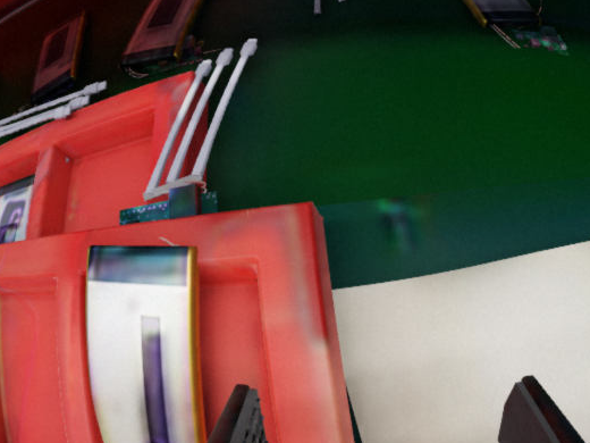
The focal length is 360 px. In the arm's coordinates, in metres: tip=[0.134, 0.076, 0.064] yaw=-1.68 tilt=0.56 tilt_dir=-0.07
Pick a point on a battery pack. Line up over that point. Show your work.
Battery pack: at (129, 377)
Where the gripper would land: (375, 388)
Error right in the image: about -0.102 m
Error up in the image: about 0.002 m
Image right, in the arm's axes = (cos(yaw), sin(yaw)) = (cos(-1.68), sin(-1.68)) = (-0.109, -0.994)
Image up, in the arm's axes = (-sin(yaw), cos(yaw)) = (0.994, -0.109)
Move = error right * image right + error up * image up = -0.102 * (-0.109, -0.994) + 0.002 * (0.994, -0.109) = (0.013, 0.101) m
Goal = tip + move = (0.134, 0.076) + (0.013, 0.101) = (0.147, 0.177) m
Distance to move = sqrt(0.013^2 + 0.101^2) = 0.102 m
Lined up to begin with (within 0.02 m)? 0.102 >= 0.02, so no
